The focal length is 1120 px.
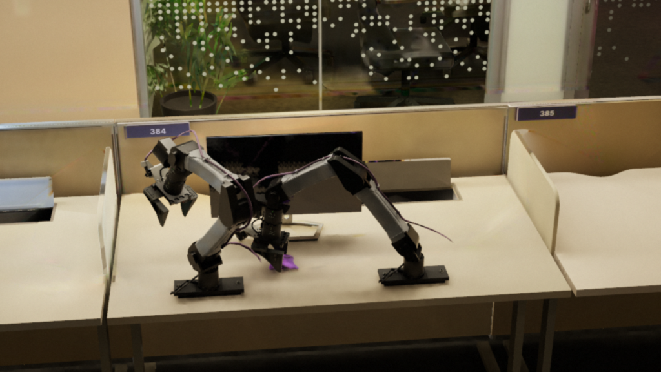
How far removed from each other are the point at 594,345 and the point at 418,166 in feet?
3.58

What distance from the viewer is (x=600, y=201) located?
3.89 m

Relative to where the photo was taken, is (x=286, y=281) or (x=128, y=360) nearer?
(x=286, y=281)

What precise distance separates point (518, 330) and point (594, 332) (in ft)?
2.59

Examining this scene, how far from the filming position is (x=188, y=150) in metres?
3.19

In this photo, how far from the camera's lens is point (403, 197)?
4013 millimetres

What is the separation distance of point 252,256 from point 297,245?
0.16 m

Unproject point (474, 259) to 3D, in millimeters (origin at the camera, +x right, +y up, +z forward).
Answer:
(455, -233, 3533)

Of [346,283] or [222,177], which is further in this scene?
[346,283]

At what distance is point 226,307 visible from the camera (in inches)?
129.35

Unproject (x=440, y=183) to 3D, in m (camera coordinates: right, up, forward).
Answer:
(0.393, 0.010, 3.991)

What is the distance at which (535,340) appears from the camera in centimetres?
442.6

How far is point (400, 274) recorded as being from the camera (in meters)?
3.42

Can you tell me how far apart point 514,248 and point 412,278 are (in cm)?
41.0

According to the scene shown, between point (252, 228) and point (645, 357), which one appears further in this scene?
point (645, 357)

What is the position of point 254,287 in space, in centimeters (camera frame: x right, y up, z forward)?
(-22.9, -30.6, 338.6)

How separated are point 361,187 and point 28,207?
1.27 m

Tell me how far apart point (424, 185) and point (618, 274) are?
2.683 feet

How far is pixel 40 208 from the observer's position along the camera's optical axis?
3874 millimetres

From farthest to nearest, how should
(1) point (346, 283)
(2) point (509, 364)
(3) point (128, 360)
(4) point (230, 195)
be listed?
1. (3) point (128, 360)
2. (2) point (509, 364)
3. (1) point (346, 283)
4. (4) point (230, 195)

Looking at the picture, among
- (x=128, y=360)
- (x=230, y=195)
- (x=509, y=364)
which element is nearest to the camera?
(x=230, y=195)

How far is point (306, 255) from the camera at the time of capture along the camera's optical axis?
355.8 centimetres

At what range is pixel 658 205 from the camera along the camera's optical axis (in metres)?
3.87
